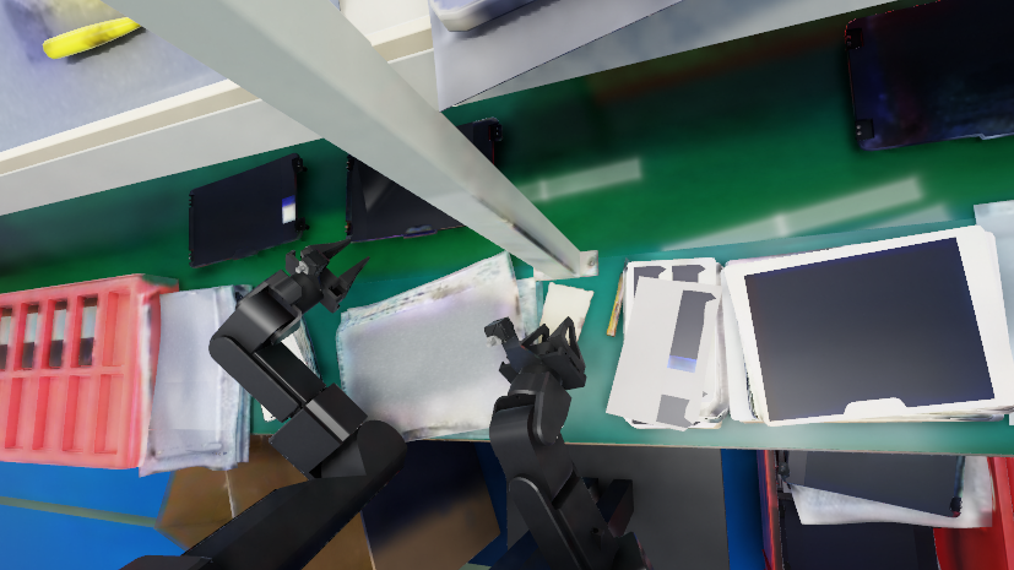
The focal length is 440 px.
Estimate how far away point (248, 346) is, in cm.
63.7
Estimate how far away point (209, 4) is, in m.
0.181
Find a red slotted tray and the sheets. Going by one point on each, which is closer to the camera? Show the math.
Red slotted tray: pixel (98, 425), depth ≈ 99.4 cm
Sheets: pixel (803, 340), depth ≈ 57.1 cm
Depths: 57.1 < 99.4
Closer: sheets
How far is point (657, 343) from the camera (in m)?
0.648
